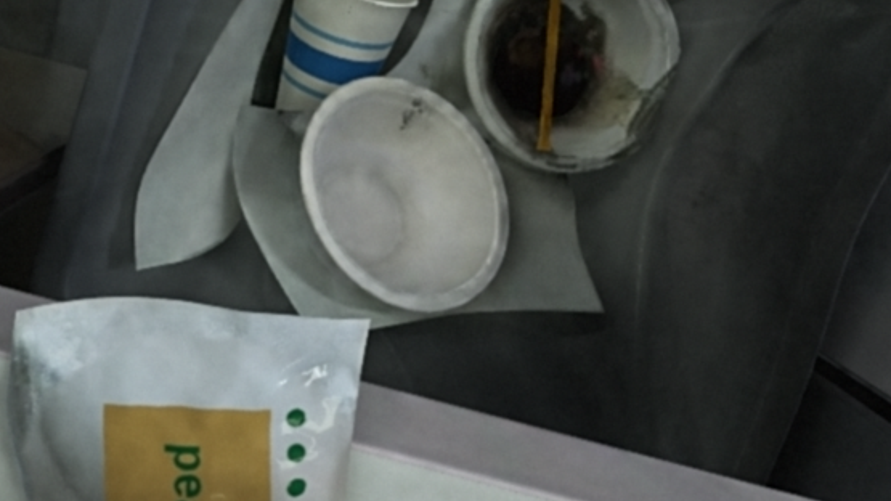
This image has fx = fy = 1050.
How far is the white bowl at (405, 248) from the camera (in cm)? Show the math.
True size ≈ 15.4 cm
Edges: (318, 108), (490, 280)
Size in pixels = sqrt((490 - 318)^2 + (280 - 108)^2) = 243 px
Depth = focal length * true size / size in pixels = 1050 * 15.4 / 243 = 66.5 cm
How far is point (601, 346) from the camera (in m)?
0.712
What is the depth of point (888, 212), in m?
0.641
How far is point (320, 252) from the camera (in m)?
0.681
